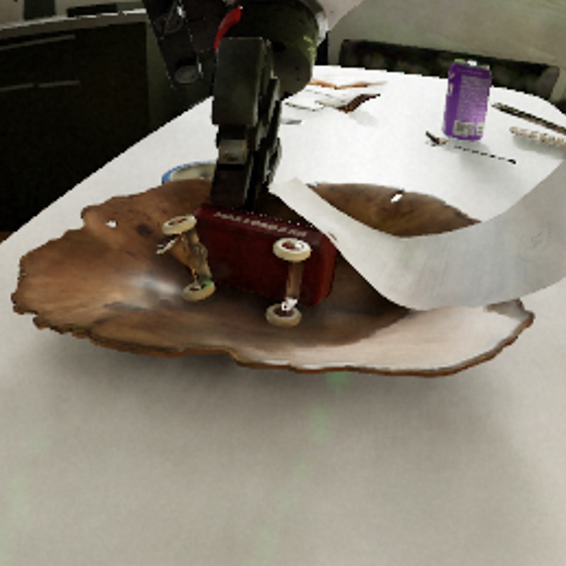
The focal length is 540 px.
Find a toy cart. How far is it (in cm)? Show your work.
Location: (204, 252)
Edge pixels: (168, 244), (332, 285)
Size in the image = sqrt((332 - 168)^2 + (285 - 244)^2) = 169 px
True size: about 10.8 cm
Distance from the camera = focal length * true size / size in the image = 540 * 10.8 / 169 = 34.5 cm
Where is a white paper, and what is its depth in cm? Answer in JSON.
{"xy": [401, 267], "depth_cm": 34.9}
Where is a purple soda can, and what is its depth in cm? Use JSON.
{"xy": [460, 88], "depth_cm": 70.4}
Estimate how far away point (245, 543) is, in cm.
21.3
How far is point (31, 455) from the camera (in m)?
0.242
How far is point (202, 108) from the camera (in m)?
0.868
